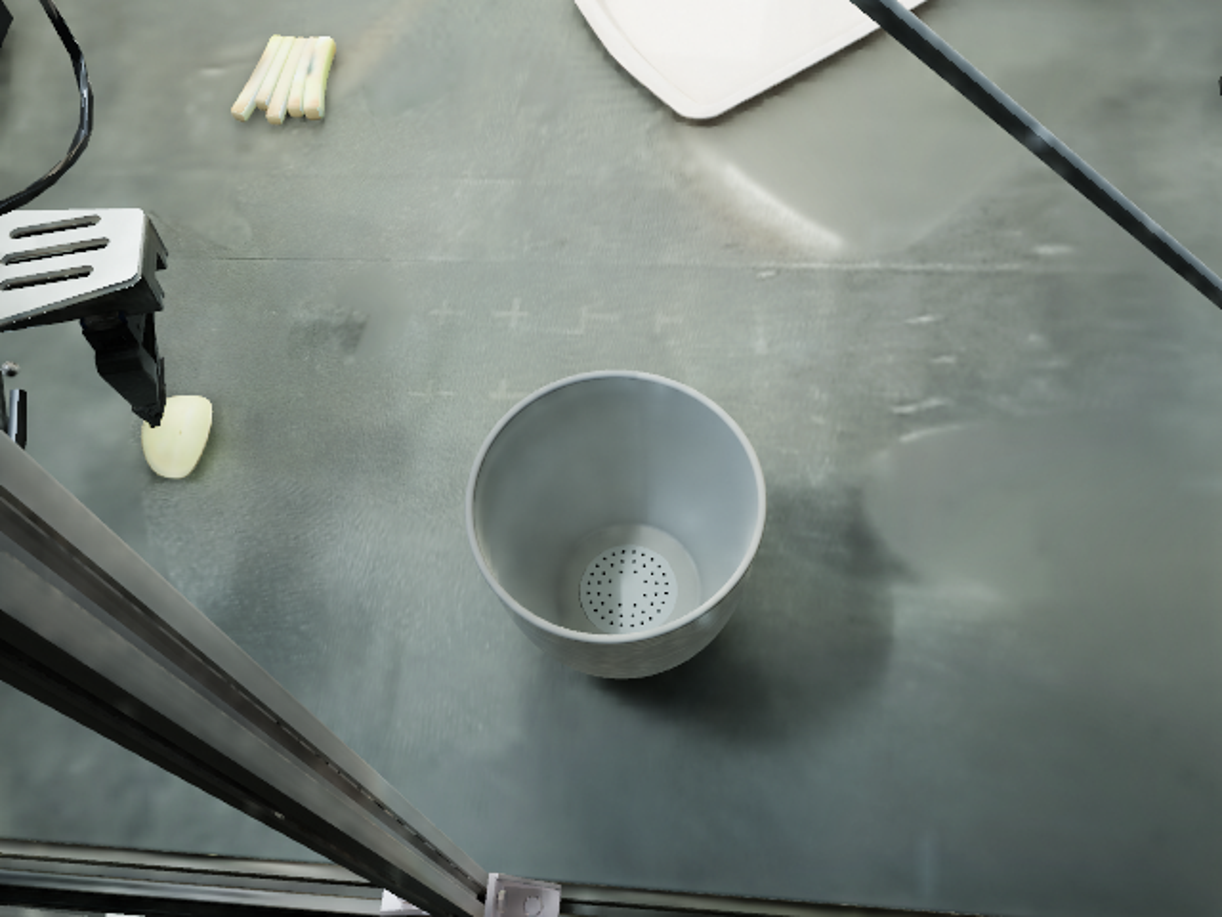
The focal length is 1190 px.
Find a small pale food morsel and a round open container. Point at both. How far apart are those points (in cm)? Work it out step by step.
Small pale food morsel: at (168, 446), depth: about 63.6 cm
Round open container: at (545, 476), depth: about 56.1 cm
Gap across the image: about 20.6 cm
Depth gap = 63.6 - 56.1 = 7.5 cm
Distance = sqrt(gap across the image^2 + depth gap^2) = sqrt(20.6^2 + 7.5^2) = 21.9 cm
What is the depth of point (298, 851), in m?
0.544
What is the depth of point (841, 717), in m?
0.555
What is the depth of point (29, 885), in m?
0.526
